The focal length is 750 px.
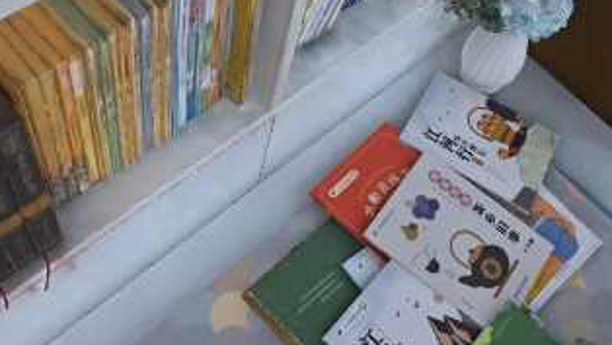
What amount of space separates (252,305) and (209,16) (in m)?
0.397

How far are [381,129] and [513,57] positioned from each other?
0.223m

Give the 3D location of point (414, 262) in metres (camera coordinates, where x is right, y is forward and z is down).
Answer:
(0.140, 0.979, 0.116)

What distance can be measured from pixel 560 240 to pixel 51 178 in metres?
0.682

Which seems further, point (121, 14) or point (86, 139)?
point (86, 139)

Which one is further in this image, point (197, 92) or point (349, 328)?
point (349, 328)

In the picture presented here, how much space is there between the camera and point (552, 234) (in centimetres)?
104.8

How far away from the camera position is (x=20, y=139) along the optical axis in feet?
1.908

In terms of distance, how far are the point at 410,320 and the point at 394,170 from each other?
0.694 feet

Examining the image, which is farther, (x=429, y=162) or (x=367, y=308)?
(x=429, y=162)

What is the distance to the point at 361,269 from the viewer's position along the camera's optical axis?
98.2 centimetres

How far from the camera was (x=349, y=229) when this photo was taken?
0.998 metres

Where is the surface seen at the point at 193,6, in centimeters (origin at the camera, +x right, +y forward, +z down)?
(-10.1, 68.1, -15.0)

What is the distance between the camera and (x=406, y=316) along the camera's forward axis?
95.2 cm

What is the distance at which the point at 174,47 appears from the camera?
0.702m

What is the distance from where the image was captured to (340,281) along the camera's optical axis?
978mm

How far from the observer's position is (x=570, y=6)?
0.999m
